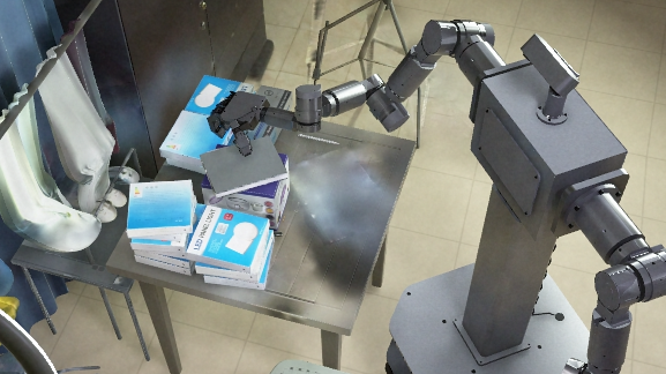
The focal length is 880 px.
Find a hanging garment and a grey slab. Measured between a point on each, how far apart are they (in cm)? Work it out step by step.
Hanging garment: pixel (65, 102), depth ≈ 247.0 cm
Grey slab: pixel (233, 174), depth ≈ 243.9 cm
Difference across the image ≈ 51.7 cm
Depth difference = 247.0 − 243.9 = 3.1 cm
Straight-line distance = √(difference across the image² + depth difference²) = √(51.7² + 3.1²) = 51.8 cm
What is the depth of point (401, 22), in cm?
414.4
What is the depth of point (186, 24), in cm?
316.4
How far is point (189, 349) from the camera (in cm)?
313.6
